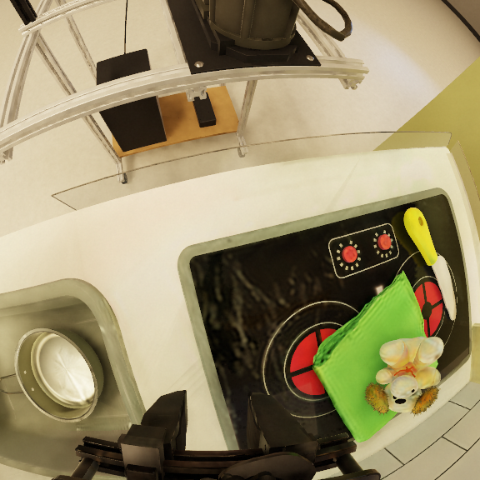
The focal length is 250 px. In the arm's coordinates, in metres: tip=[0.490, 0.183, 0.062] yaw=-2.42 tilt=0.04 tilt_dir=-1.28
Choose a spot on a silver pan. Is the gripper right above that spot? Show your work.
Silver pan: at (65, 373)
Spot straight below the gripper: (212, 377)
Gap right in the picture ≈ -0.152 m
Gap up in the picture ≈ -0.038 m
Picture right, in the arm's axes = (cos(yaw), sin(yaw)) = (cos(-2.42), sin(-2.42)) = (-0.751, -0.661)
Picture up, in the arm's axes = (-sin(yaw), cos(yaw)) = (0.661, -0.751)
Move = gap right × picture right + gap up × picture up = -0.152 × (-0.751, -0.661) + (-0.038) × (0.661, -0.751) = (0.089, 0.129) m
New position = tip + move = (0.490, 0.183) + (0.089, 0.129) = (0.579, 0.312) m
Distance to move = √(0.089² + 0.129²) = 0.157 m
Lined up (within 0.02 m)? 0.157 ≥ 0.02, so no
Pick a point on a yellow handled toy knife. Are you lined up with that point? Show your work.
Yellow handled toy knife: at (438, 265)
Spot straight below the gripper: (212, 377)
Gap right in the picture ≈ 0.203 m
Gap up in the picture ≈ 0.070 m
Picture right, in the arm's axes = (cos(yaw), sin(yaw)) = (cos(-2.42), sin(-2.42)) = (-0.751, -0.661)
Picture up, in the arm's axes = (-sin(yaw), cos(yaw)) = (0.661, -0.751)
Move = gap right × picture right + gap up × picture up = 0.203 × (-0.751, -0.661) + 0.070 × (0.661, -0.751) = (-0.106, -0.187) m
New position = tip + move = (0.490, 0.183) + (-0.106, -0.187) = (0.384, -0.004) m
Distance to move = √((-0.106)² + (-0.187)²) = 0.215 m
Lined up (within 0.02 m)? 0.215 ≥ 0.02, so no
